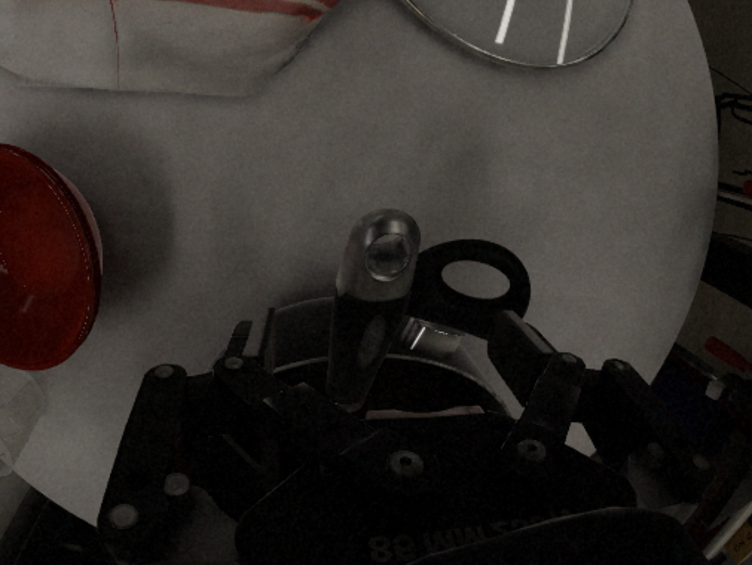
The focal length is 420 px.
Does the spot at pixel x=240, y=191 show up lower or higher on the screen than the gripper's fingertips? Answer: The spot at pixel x=240, y=191 is higher in the photo.
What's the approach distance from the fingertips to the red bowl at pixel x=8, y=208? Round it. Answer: 0.12m.
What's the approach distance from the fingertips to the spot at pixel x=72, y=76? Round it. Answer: 0.13m.
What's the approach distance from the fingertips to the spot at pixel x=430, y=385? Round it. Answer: 0.13m.
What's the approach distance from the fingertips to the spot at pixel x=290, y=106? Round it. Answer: 0.14m.
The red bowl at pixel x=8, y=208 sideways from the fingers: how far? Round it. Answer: Looks like 0.27m to the left.
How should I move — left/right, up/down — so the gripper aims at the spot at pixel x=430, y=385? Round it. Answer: Move 0.07m to the right and 0.13m down to align with the spot at pixel x=430, y=385.
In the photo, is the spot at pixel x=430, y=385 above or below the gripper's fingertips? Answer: In the photo, the spot at pixel x=430, y=385 is below the gripper's fingertips.
